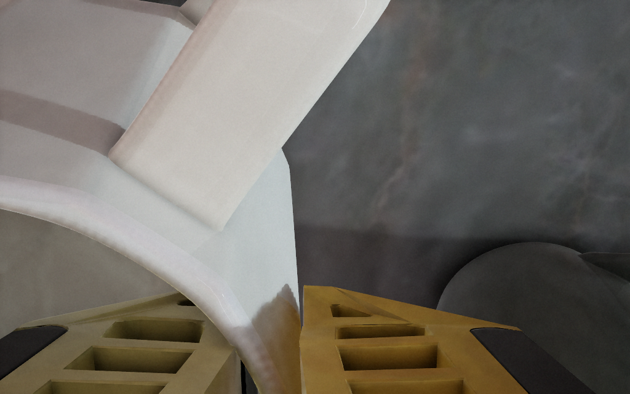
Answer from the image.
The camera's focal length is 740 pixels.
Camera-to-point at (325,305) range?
It's 100 mm away.

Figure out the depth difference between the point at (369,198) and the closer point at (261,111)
Estimated 138 mm.

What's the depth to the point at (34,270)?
Maybe 173 mm.

